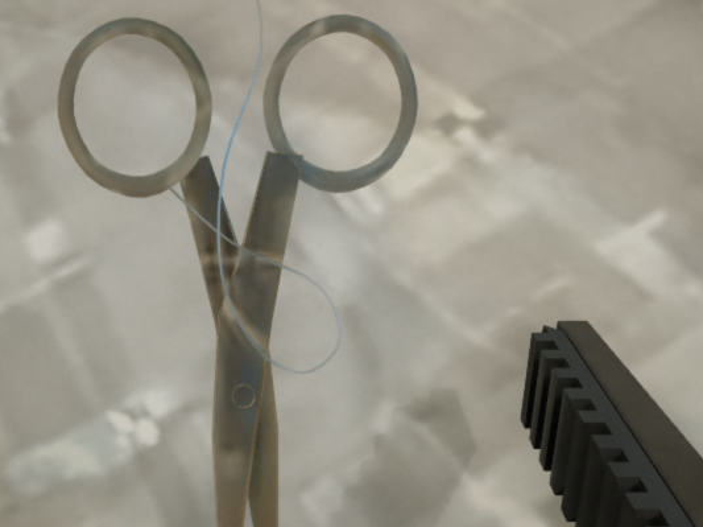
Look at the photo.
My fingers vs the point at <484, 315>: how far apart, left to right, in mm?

33 right

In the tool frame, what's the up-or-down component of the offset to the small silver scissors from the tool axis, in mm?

18 down

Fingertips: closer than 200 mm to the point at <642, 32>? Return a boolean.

true

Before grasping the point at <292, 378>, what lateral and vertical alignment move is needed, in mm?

5 right; 10 down

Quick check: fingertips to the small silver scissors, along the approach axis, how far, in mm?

10

